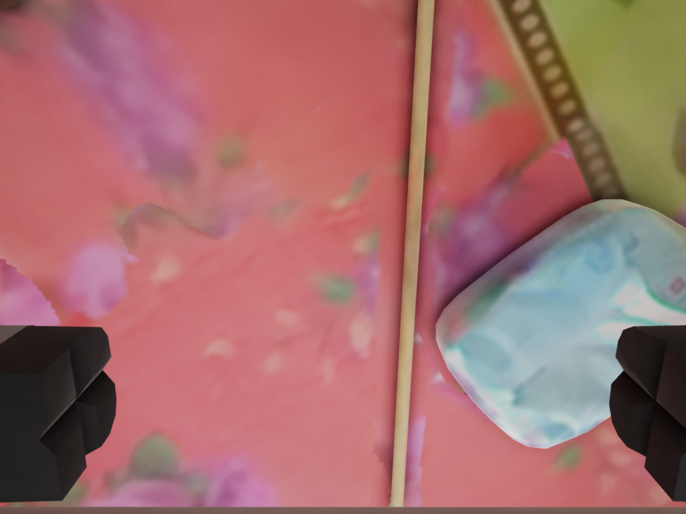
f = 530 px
Depth estimate for the long thin stick at pixel (405, 349), please. Tell me briefly.
Answer:
Close to 34.1 cm.
Give the depth of pixel (147, 17) relative to the camera. Tell me briefly.
Answer:
29.6 cm or so.
Which would the camera see as farther away: pixel (422, 24) or pixel (278, 391)? Tell me briefly.
Answer:
The more distant is pixel (278, 391).
